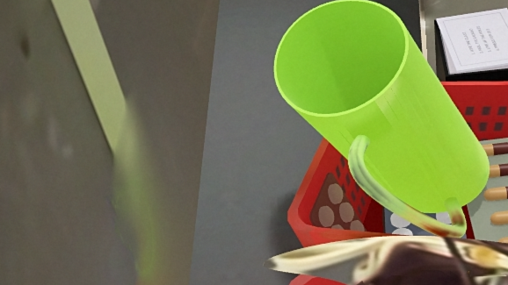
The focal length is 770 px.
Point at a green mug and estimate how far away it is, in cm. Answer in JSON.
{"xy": [378, 103], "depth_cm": 29.0}
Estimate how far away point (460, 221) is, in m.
0.33
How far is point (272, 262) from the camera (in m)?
0.28
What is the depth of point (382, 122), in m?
0.30
